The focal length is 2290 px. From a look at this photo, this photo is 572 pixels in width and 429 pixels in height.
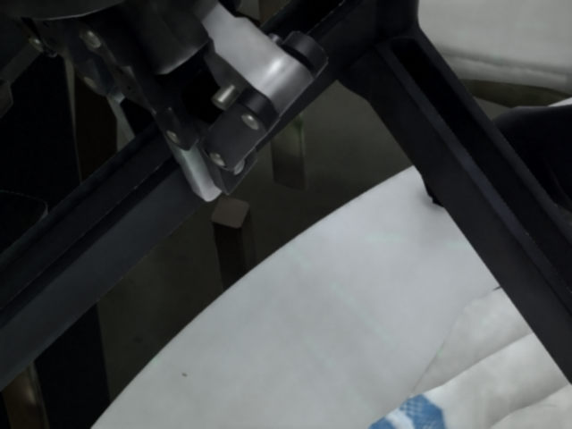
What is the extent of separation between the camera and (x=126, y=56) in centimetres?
58.0

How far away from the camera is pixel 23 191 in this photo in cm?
101.9

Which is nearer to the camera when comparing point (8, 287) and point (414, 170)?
point (8, 287)

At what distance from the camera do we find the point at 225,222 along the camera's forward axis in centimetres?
141.9

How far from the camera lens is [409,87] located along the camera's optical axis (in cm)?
70.4

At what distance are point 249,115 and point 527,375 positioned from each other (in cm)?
27.3

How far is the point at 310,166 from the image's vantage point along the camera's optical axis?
1.97m

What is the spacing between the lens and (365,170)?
1962mm

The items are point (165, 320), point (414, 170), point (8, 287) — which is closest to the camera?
point (8, 287)

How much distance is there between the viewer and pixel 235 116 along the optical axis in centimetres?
57.2

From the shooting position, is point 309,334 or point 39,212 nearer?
point 39,212

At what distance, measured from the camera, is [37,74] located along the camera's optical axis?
991mm

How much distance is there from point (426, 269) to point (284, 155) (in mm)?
138

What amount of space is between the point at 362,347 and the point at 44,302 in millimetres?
311

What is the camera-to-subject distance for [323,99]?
2.02 m

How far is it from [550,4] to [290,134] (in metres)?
0.47

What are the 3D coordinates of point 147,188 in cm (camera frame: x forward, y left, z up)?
(64.1, 3.9, 0.7)

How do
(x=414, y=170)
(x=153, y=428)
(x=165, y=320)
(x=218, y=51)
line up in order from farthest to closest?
(x=165, y=320) > (x=414, y=170) > (x=153, y=428) > (x=218, y=51)

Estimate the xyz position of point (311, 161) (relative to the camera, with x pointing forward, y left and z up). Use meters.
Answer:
(1.970, -0.022, 0.046)

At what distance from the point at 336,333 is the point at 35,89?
180 millimetres

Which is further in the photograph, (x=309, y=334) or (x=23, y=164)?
(x=23, y=164)

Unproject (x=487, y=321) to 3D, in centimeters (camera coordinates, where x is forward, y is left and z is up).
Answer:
(83.9, -7.4, -3.9)

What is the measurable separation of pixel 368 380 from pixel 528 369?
0.11 m
